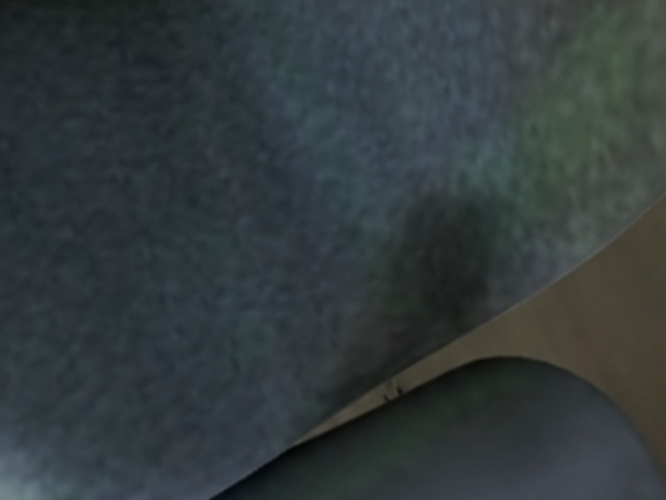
The distance between the lens and the chair @ (x=77, y=331) is 671 mm.
The estimated depth of point (x=530, y=212) from the camera is 571 mm.
The photo places point (x=623, y=37) at a depth of 457 mm.
Between point (x=462, y=181) and point (x=316, y=223), the nearer to the camera turns out to be point (x=462, y=181).
Point (x=4, y=354) appears at a camera distance of 653 mm.
In camera coordinates, point (x=539, y=484) has a depth of 676 mm.
